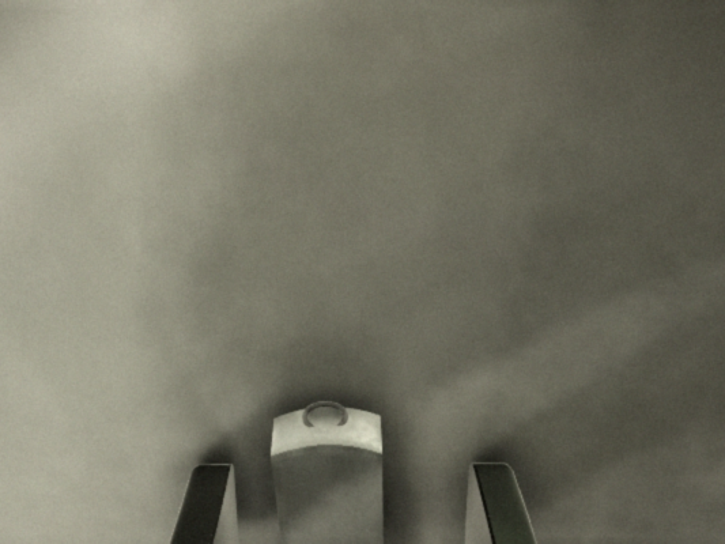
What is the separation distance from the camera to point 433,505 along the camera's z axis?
0.476 ft

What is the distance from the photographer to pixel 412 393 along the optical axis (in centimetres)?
12.9

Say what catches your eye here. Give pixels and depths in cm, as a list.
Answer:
- usb flash drive (325, 505): 13.0 cm

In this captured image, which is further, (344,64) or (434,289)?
(434,289)

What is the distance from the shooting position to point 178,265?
0.11m

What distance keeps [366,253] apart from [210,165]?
0.03 metres

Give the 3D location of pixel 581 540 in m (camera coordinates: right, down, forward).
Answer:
(0.041, 0.050, 0.152)

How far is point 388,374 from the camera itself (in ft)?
0.41

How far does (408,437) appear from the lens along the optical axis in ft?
0.44

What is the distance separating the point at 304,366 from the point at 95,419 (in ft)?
0.12

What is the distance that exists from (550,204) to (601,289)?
0.02m

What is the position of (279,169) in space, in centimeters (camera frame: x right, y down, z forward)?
(-1.1, -1.3, 10.4)

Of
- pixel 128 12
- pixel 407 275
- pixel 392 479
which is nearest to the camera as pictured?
pixel 128 12

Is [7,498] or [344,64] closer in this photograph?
[344,64]

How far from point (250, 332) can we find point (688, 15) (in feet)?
0.24

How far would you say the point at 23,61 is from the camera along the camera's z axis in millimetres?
95

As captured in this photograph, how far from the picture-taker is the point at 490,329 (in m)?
0.12

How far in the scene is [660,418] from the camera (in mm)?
133
